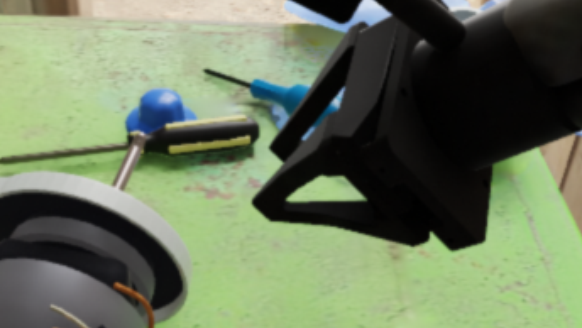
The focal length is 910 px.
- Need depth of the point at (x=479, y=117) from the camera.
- 13.1 in
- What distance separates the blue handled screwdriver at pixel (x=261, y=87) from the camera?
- 28.7 in
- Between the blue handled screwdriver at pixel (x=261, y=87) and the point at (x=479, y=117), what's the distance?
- 16.1 in
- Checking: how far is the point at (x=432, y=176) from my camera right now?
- 13.2 in
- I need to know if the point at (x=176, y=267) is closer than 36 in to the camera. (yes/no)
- yes
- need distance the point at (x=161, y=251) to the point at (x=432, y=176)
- 7.7 in
